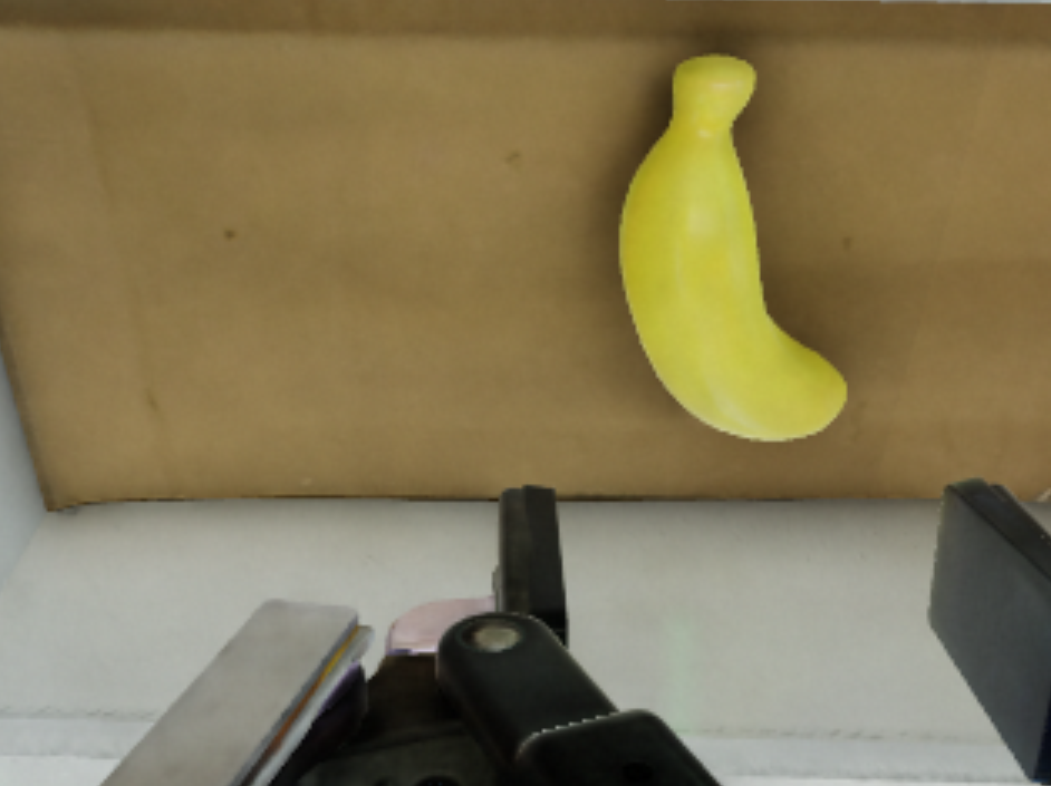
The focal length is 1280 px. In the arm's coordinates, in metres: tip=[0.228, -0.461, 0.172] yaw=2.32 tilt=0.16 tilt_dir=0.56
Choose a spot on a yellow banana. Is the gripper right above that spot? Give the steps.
Yellow banana: at (691, 225)
Spot straight below the gripper: (672, 246)
Gap right in the image ≈ 0.003 m
Gap up in the image ≈ 0.005 m
Image right, in the arm's axes = (cos(yaw), sin(yaw)) = (cos(2.32), sin(2.32)) = (-0.681, 0.732)
Image up, in the arm's axes = (-sin(yaw), cos(yaw)) = (-0.732, -0.681)
Move = gap right × image right + gap up × image up = 0.003 × (-0.681, 0.732) + 0.005 × (-0.732, -0.681) = (-0.006, -0.001) m
New position = tip + move = (0.228, -0.461) + (-0.006, -0.001) = (0.222, -0.462) m
Length of the move = √((-0.006)² + (-0.001)²) = 0.006 m
Lined up (within 0.02 m)? 0.006 < 0.02, so yes
